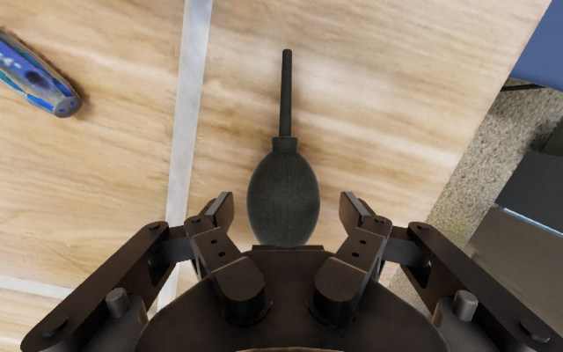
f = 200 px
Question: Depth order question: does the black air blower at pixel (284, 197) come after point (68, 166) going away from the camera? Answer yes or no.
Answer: no

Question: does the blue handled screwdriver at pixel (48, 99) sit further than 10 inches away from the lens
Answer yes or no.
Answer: no

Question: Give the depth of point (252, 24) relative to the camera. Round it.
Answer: 5 inches

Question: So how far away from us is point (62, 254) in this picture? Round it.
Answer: 8 inches

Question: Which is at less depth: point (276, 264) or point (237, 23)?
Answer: point (276, 264)

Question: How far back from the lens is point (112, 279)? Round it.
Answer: 3 inches

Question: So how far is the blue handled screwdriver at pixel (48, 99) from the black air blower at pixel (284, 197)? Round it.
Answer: 7 inches

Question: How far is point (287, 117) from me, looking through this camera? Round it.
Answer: 5 inches

